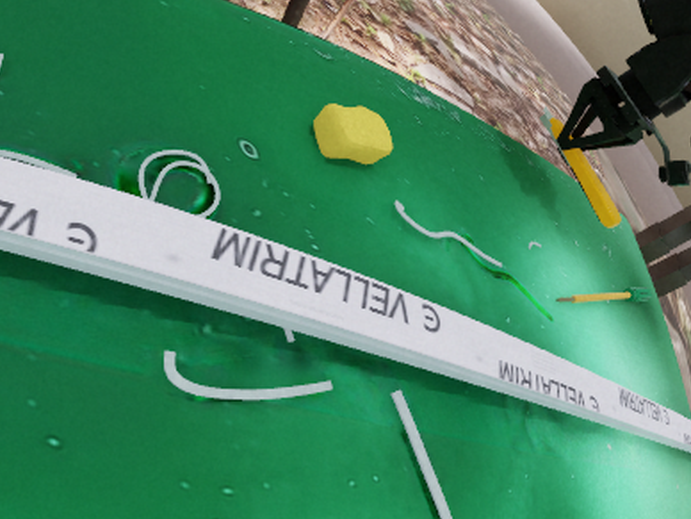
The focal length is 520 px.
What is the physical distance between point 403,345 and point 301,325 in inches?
2.38

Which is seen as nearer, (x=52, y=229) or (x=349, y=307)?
(x=52, y=229)

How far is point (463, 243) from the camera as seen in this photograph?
1.361 feet

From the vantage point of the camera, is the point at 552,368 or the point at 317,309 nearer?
the point at 317,309

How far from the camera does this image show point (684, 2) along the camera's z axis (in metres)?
0.411

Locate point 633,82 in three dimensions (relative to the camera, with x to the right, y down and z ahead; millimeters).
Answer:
(297, -192, 469)

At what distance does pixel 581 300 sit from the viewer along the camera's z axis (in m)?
0.505

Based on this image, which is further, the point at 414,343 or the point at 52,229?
the point at 414,343

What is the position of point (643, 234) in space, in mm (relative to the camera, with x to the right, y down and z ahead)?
(704, -87, 1105)

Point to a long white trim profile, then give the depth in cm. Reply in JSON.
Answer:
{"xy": [408, 325], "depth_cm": 28.3}

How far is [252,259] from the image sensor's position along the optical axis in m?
0.240

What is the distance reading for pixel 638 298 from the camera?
62.0 centimetres

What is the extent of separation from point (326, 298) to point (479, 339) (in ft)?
0.383

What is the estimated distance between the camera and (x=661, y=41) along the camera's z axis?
43.1 cm

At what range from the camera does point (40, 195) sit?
191 mm

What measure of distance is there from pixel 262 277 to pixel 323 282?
35 mm

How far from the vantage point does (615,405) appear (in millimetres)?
408

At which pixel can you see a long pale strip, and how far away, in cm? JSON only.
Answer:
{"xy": [403, 407], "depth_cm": 28.9}

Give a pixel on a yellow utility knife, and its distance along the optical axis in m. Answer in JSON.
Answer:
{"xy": [585, 181], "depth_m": 0.534}

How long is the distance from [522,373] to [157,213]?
250 mm
